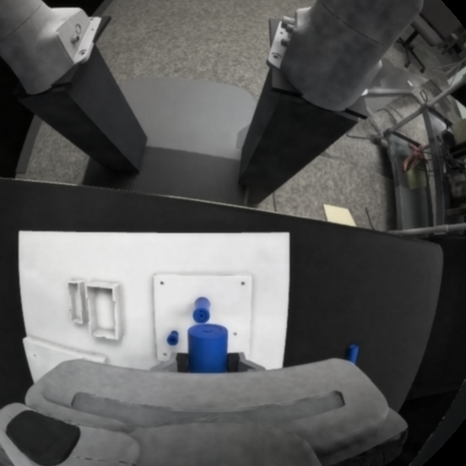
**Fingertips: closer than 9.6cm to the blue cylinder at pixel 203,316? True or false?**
True

